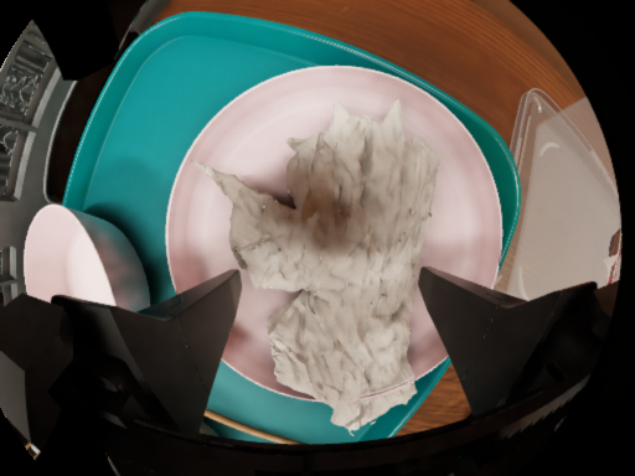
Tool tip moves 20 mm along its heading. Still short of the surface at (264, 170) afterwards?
yes
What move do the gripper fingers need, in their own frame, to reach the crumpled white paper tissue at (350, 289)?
right by 10 mm, down by 9 mm, forward by 6 mm
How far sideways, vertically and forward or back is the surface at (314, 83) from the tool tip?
left by 8 mm, up by 95 mm, forward by 36 mm
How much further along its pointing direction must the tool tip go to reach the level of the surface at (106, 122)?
47 mm
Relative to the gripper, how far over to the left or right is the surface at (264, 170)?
left by 35 mm
